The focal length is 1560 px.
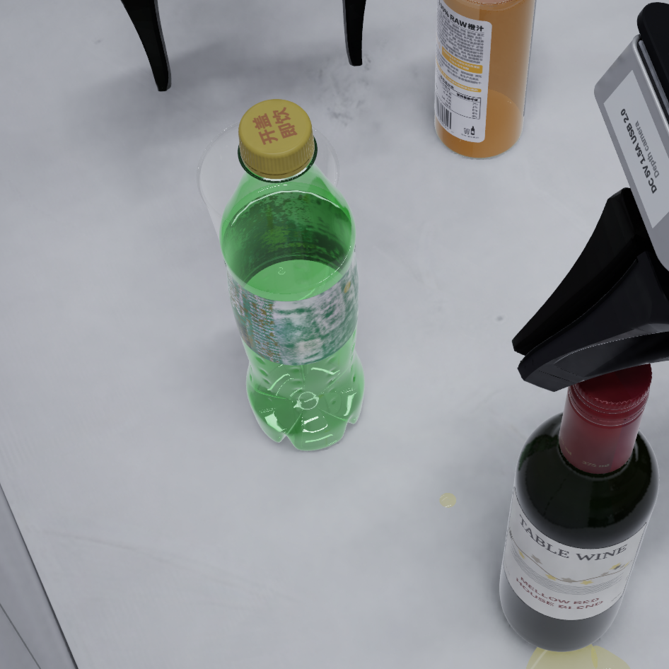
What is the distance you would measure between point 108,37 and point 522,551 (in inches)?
18.39

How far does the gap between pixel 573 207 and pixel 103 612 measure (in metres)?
0.353

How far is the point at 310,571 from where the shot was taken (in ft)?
2.614

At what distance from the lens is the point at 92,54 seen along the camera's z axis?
0.977 metres

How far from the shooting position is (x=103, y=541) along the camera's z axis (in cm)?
81.0

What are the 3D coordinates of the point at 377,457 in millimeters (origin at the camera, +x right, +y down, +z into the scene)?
(23, 66, 828)

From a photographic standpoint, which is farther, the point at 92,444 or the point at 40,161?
the point at 40,161

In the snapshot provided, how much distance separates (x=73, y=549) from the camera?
808mm

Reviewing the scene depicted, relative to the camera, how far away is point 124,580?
31.44 inches

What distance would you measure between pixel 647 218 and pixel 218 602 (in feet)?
1.364

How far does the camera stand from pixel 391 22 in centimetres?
98.1

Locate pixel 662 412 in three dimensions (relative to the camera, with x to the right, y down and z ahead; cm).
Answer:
(17.7, 4.2, 83.4)

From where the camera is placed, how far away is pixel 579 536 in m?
0.642

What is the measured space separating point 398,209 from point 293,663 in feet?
0.916

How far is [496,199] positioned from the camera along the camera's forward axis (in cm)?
90.9

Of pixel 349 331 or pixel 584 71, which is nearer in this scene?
pixel 349 331
